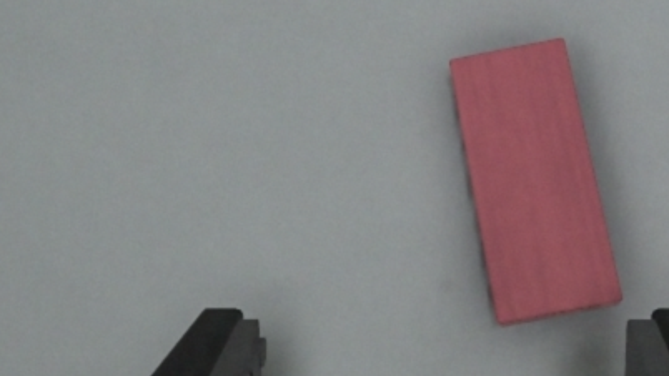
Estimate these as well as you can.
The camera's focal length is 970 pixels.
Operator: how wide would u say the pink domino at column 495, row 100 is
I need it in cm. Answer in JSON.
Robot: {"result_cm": 1.9}
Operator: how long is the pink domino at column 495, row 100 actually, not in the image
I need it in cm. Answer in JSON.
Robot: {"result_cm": 4.3}
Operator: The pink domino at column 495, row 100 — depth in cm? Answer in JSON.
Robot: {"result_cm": 15.4}
